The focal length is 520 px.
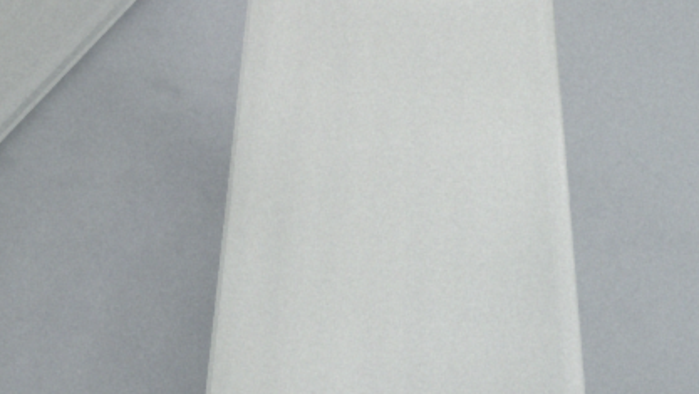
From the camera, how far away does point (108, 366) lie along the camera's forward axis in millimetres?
149

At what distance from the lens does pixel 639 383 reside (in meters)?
0.152

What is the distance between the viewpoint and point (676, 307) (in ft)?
0.516

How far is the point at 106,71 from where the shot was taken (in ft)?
0.543

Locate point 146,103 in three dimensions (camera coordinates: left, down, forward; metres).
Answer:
(0.059, -0.031, 0.164)

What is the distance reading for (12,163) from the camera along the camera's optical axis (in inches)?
6.24

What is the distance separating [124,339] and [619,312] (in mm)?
140

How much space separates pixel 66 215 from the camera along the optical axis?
0.512 ft

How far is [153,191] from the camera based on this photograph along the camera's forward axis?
0.158m

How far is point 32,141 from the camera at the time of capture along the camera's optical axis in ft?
0.525

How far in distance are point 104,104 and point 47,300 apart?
0.182ft

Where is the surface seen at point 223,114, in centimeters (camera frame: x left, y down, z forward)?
(3.7, -2.8, 16.4)

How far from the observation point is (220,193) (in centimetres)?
15.9

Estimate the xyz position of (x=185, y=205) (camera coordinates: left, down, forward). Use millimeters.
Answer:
(45, 0, 158)
